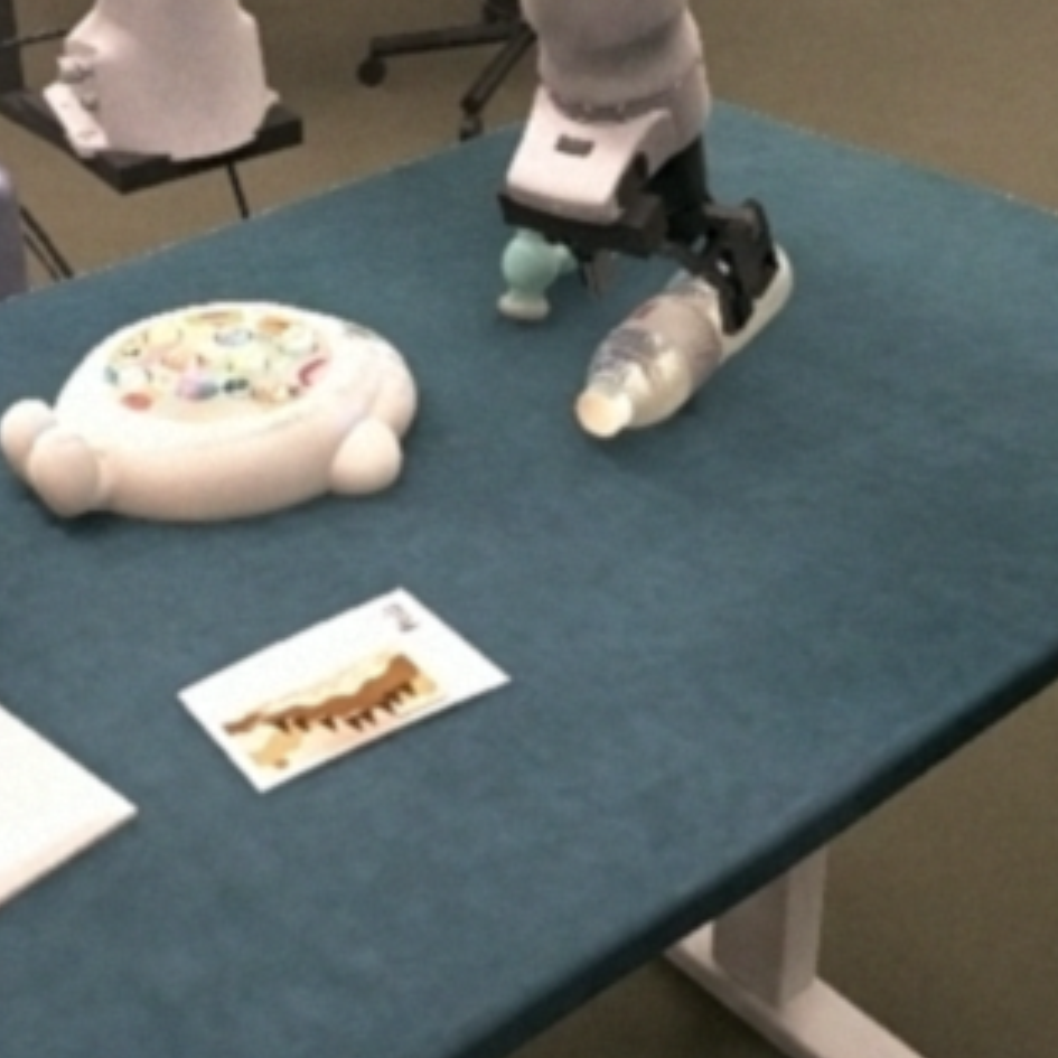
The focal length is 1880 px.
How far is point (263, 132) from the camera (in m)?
1.561
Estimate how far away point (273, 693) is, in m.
0.946
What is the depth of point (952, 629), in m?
0.969
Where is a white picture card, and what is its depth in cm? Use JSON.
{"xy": [250, 710], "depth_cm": 93.6}
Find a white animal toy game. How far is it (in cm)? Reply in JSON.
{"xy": [122, 438], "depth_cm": 109.2}
